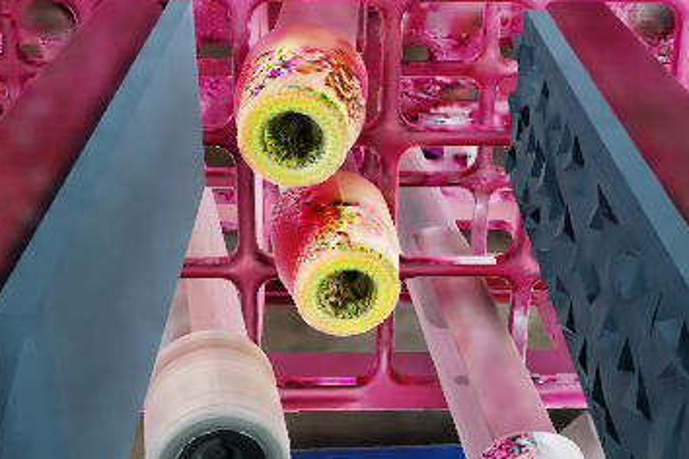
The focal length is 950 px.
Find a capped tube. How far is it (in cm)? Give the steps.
Position in the image: (195, 450)
Endpoints: (144, 434), (285, 425)
Span in pixels = √((285 - 144)² + (434 - 425)²) = 141 px
Physical span ≈ 1.5 cm
Depth = focal length × physical span / span in pixels = 950 × 1.5 / 141 = 10.1 cm
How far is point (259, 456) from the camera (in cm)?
10.2
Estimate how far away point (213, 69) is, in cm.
15.8
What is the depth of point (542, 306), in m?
0.169
